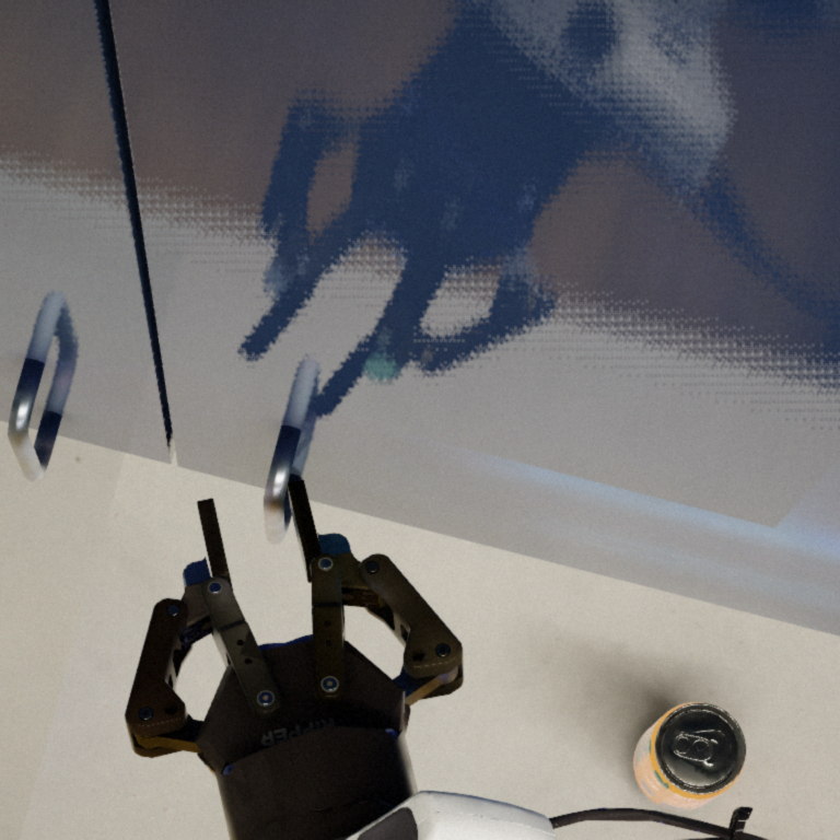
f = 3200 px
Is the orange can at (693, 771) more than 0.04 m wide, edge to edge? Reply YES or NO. YES.
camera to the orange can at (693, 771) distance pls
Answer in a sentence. The camera is separated from the orange can at (693, 771) by 1.89 m.
